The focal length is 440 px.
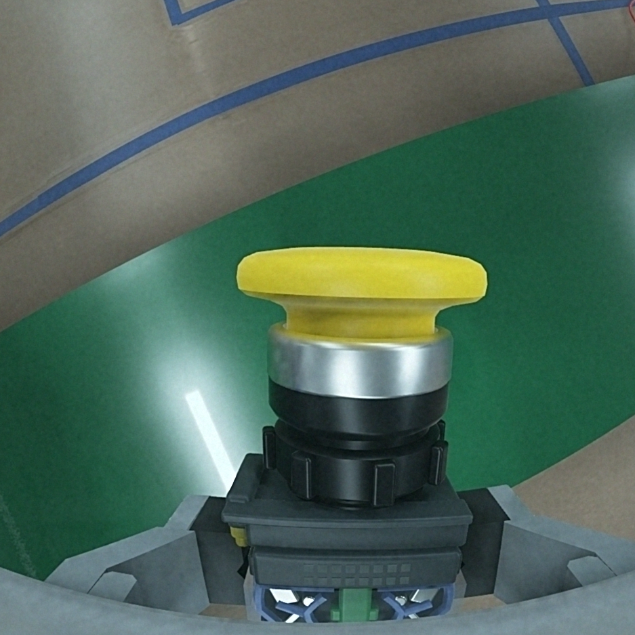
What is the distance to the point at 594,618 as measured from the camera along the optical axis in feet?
0.097

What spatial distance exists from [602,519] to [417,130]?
0.290 m

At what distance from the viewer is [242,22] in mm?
228

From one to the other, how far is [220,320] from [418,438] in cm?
11.9

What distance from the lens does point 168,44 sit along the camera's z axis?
23.0cm

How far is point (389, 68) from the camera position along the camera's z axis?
22.7 centimetres

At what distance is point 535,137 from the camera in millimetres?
158

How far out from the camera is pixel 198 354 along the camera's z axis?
0.557ft

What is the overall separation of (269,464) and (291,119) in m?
0.212

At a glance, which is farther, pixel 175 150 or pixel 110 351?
pixel 175 150

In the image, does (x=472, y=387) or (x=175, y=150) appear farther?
(x=175, y=150)

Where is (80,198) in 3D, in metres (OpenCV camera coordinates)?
(-0.148, -0.071, 0.237)

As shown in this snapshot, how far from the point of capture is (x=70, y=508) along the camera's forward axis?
0.581 ft

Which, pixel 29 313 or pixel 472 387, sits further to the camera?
pixel 29 313

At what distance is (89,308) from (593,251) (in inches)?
8.58

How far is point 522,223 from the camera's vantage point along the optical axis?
6.41 inches

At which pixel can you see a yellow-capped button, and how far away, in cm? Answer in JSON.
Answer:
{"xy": [367, 395], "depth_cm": 5.6}

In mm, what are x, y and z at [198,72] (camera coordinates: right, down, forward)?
(-75, -148, 231)
